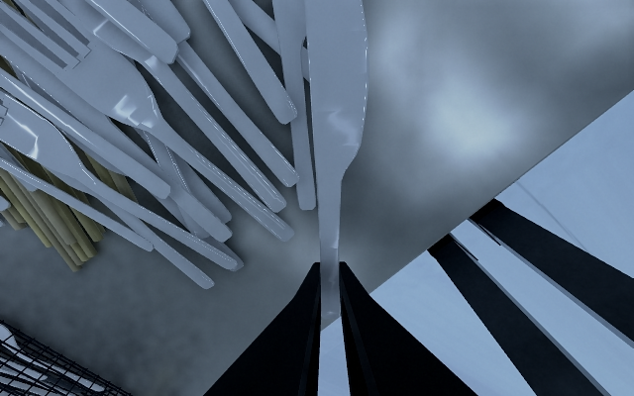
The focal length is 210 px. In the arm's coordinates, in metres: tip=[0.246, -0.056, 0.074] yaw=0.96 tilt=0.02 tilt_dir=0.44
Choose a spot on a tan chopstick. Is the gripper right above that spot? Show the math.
Tan chopstick: at (24, 212)
Where the gripper would land: (326, 228)
Gap right in the image ≈ -0.196 m
Gap up in the image ≈ 0.022 m
Image right, in the arm's axes = (cos(yaw), sin(yaw)) = (cos(0.96), sin(0.96)) = (0.574, 0.819)
Image up, in the arm's axes = (-sin(yaw), cos(yaw)) = (-0.819, 0.574)
Move = gap right × image right + gap up × image up = -0.196 × (0.574, 0.819) + 0.022 × (-0.819, 0.574) = (-0.131, -0.148) m
Target = tip + move = (0.246, -0.056) + (-0.131, -0.148) = (0.115, -0.204) m
Distance to move = √((-0.131)² + (-0.148)²) = 0.198 m
Lined up (within 0.02 m)? 0.198 ≥ 0.02, so no
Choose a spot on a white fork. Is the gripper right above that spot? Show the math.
White fork: at (59, 194)
Where the gripper would land: (326, 228)
Gap right in the image ≈ -0.145 m
Gap up in the image ≈ 0.039 m
Image right, in the arm's axes = (cos(yaw), sin(yaw)) = (cos(0.96), sin(0.96)) = (0.574, 0.819)
Image up, in the arm's axes = (-sin(yaw), cos(yaw)) = (-0.819, 0.574)
Move = gap right × image right + gap up × image up = -0.145 × (0.574, 0.819) + 0.039 × (-0.819, 0.574) = (-0.115, -0.096) m
Target = tip + move = (0.246, -0.056) + (-0.115, -0.096) = (0.131, -0.152) m
Distance to move = √((-0.115)² + (-0.096)²) = 0.150 m
Lined up (within 0.02 m)? 0.150 ≥ 0.02, so no
